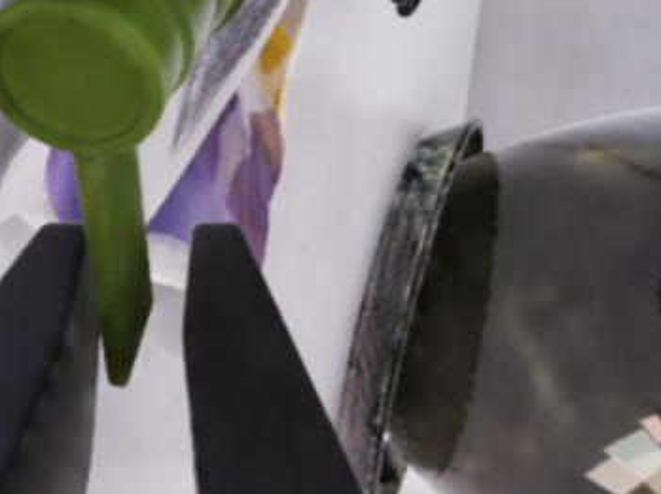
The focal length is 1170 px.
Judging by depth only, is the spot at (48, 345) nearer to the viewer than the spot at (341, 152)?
yes

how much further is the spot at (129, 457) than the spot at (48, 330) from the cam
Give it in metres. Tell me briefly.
About 0.137 metres further away.

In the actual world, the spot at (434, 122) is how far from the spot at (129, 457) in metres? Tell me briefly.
Straight line: 0.331 metres.

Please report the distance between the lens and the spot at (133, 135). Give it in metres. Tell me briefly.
The depth is 0.077 metres.

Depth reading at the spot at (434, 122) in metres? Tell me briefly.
0.527 metres or so.

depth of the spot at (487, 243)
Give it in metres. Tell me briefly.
The camera is 0.451 metres from the spot at (487, 243).

